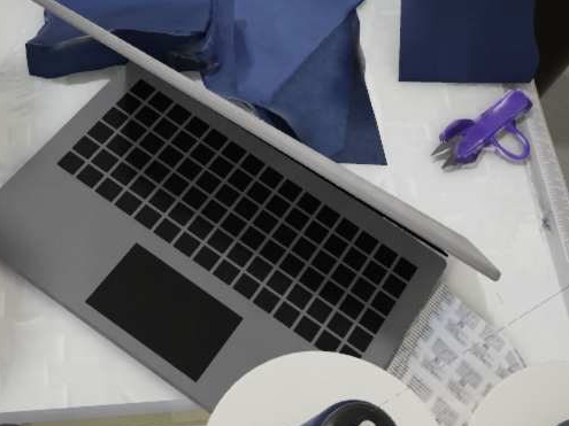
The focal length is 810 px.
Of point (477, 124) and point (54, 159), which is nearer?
point (54, 159)

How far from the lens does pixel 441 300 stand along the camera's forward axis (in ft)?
2.12

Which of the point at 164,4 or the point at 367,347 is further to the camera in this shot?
the point at 164,4

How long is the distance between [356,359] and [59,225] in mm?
289

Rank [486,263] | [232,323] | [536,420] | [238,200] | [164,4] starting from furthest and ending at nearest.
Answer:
[164,4] > [238,200] > [232,323] > [486,263] > [536,420]

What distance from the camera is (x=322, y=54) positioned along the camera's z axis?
74.0 cm

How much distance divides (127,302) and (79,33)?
0.22m

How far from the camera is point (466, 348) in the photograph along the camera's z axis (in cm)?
63.2

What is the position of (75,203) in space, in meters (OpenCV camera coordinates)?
(-0.160, -0.007, 0.621)

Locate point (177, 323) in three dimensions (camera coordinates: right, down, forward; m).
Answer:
(-0.078, 0.081, 0.596)

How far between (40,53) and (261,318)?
274 millimetres

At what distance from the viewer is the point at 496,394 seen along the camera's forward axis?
423 millimetres

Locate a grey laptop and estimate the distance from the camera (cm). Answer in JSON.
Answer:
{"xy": [214, 207], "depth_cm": 64.1}

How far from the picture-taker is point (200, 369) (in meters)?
0.58

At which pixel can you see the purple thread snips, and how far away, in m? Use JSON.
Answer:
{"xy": [464, 137], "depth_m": 0.717}

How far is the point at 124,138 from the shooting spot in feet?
2.14

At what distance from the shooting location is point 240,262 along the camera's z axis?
62.5 cm

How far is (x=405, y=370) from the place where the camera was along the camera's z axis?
2.014 feet

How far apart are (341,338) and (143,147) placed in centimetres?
21.9
